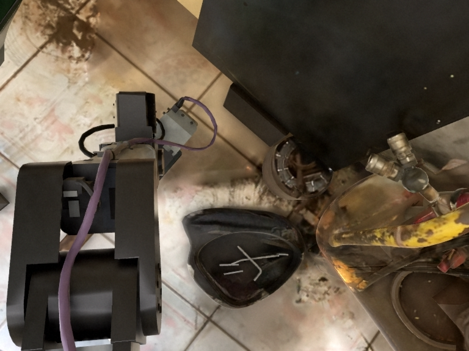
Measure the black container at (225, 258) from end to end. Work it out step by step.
True size ≈ 23.2 cm
Endpoints: (186, 263), (305, 248)
Apparent size = √((305 - 186)² + (263 - 248)²) = 120 px
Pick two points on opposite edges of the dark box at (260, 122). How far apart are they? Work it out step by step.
True size ≈ 13.2 cm
Endpoints: (227, 93), (280, 140)
Apparent size = √((280 - 227)² + (140 - 93)²) = 71 px
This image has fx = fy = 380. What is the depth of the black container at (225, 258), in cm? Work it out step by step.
Depth = focal length × true size / apparent size = 380 × 23.2 / 120 = 73.5 cm
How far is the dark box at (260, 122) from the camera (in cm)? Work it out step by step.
Depth = focal length × true size / apparent size = 380 × 13.2 / 71 = 70.6 cm
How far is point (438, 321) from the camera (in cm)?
53.8
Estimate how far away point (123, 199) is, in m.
0.261
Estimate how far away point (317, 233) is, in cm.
63.1
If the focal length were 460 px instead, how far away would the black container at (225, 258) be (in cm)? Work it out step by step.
Depth = focal length × true size / apparent size = 460 × 23.2 / 120 = 88.9 cm
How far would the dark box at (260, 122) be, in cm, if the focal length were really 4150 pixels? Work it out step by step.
Depth = focal length × true size / apparent size = 4150 × 13.2 / 71 = 771.5 cm
